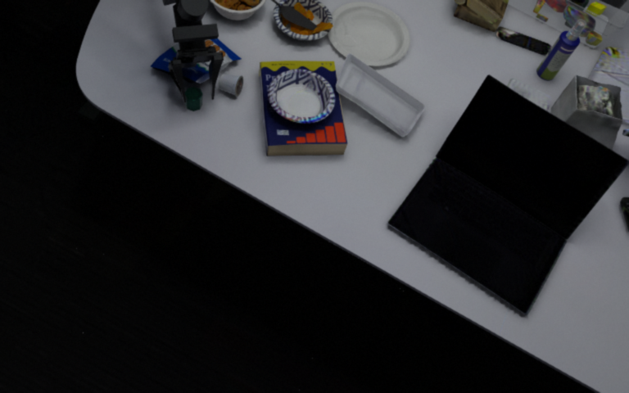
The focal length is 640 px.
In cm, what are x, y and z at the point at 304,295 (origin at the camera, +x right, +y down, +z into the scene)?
(-3.3, 32.3, 209.0)

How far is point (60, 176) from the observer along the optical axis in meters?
2.160

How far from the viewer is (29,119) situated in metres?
2.248

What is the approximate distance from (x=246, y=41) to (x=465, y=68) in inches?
22.60

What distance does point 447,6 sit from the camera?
1.791m

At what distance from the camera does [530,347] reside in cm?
132.6

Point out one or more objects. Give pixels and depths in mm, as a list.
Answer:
- spray bottle (549, 70): 1674 mm
- small white container (232, 81): 1485 mm
- green octagonal block (195, 92): 1457 mm
- white paper plate (355, 27): 1692 mm
- patterned bowl (292, 103): 1476 mm
- laptop (529, 183): 1451 mm

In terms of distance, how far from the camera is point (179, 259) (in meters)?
2.083

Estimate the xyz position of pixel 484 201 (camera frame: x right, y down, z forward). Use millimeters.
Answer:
(388, 12, 1471)

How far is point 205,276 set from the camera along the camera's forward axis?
207.0 centimetres

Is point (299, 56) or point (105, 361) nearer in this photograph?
point (299, 56)

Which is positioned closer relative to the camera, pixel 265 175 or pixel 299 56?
pixel 265 175

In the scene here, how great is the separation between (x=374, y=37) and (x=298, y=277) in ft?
2.747

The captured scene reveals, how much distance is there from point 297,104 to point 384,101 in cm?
22.4

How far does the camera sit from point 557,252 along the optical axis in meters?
1.435

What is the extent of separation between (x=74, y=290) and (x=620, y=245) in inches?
60.44

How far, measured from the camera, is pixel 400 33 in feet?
5.572

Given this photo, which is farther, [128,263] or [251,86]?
[128,263]
